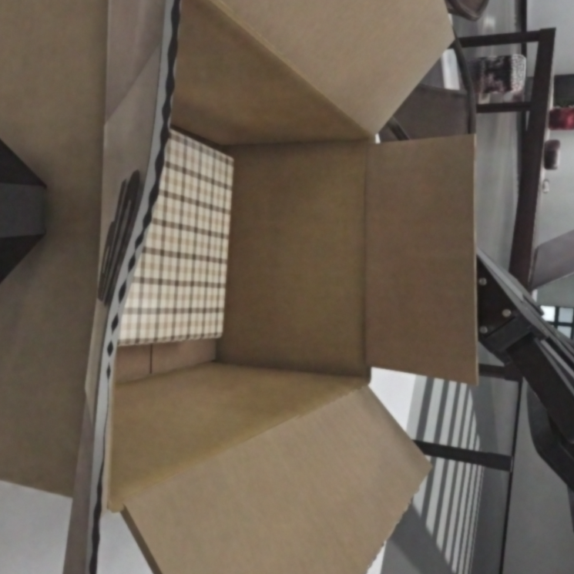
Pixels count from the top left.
estimated depth of the surface at (524, 257) (centimetres): 160.4
est. distance the surface at (155, 140) to the surface at (524, 257) (centimetres): 165.4
the surface at (79, 459) distance from the surface at (157, 328) (centimetres): 17.5
true distance the surface at (445, 196) to the surface at (442, 119) (centimetres): 163.1
depth reading for the surface at (155, 140) (centimetres): 8.3
camera proximity the surface at (552, 259) vs the surface at (79, 459): surface at (79, 459)
the surface at (157, 328) distance to camera (centimetres): 28.0
